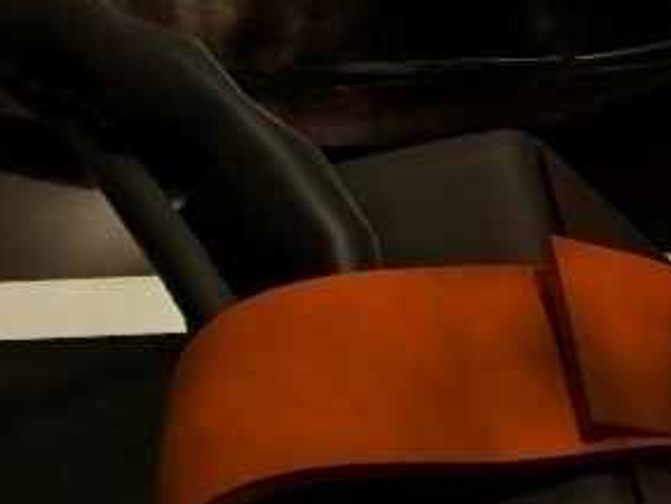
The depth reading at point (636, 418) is 17.0 inches.
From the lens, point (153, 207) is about 17.7 inches away.
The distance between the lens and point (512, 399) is 17.0 inches.
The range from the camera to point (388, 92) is 43.2 inches.
